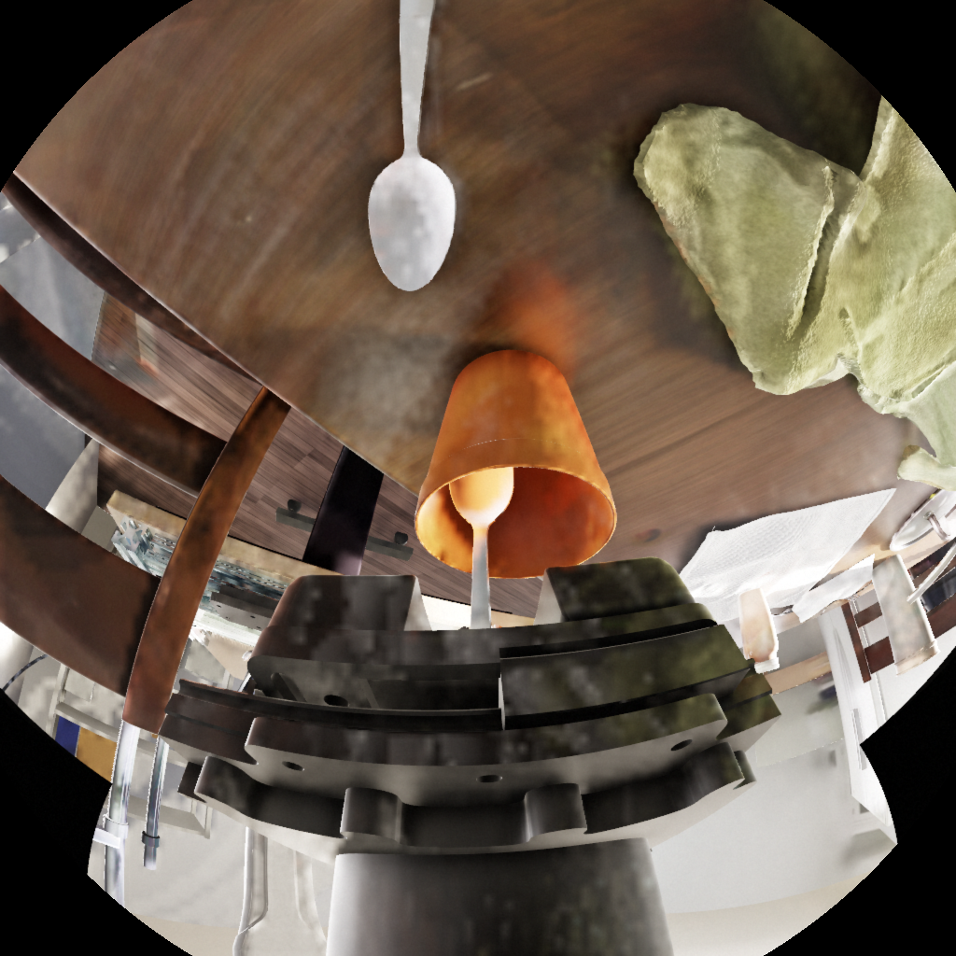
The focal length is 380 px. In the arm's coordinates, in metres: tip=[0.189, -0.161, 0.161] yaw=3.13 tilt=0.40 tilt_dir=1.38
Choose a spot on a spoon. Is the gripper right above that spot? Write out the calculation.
Spoon: at (406, 251)
Going straight down, the gripper lands at: (484, 447)
Gap right in the picture ≈ -0.030 m
Gap up in the picture ≈ 0.121 m
Picture right, in the arm's axes = (cos(yaw), sin(yaw)) = (cos(3.13), sin(3.13)) = (-1.000, 0.012)
Picture up, in the arm's axes = (-sin(yaw), cos(yaw)) = (-0.012, -1.000)
Move = gap right · picture right + gap up · picture up = -0.030 · (-1.000, 0.012) + 0.121 · (-0.012, -1.000) = (0.029, -0.121) m
Target = tip + move = (0.189, -0.161) + (0.029, -0.121) = (0.218, -0.282) m
Distance to move = √(0.029² + (-0.121)²) = 0.124 m
Lined up (within 0.02 m)? 0.124 ≥ 0.02, so no
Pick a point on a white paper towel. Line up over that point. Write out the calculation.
White paper towel: at (819, 540)
Going straight down, the gripper lands at: (484, 447)
Gap right in the picture ≈ 0.347 m
Gap up in the picture ≈ -0.099 m
Picture right, in the arm's axes = (cos(yaw), sin(yaw)) = (cos(3.13), sin(3.13)) = (-1.000, 0.012)
Picture up, in the arm's axes = (-sin(yaw), cos(yaw)) = (-0.012, -1.000)
Move = gap right · picture right + gap up · picture up = 0.347 · (-1.000, 0.012) + (-0.099) · (-0.012, -1.000) = (-0.346, 0.103) m
Target = tip + move = (0.189, -0.161) + (-0.346, 0.103) = (-0.157, -0.058) m
Distance to move = √((-0.346)² + 0.103²) = 0.361 m
Lined up before the move (within 0.02 m)? 0.361 ≥ 0.02, so no
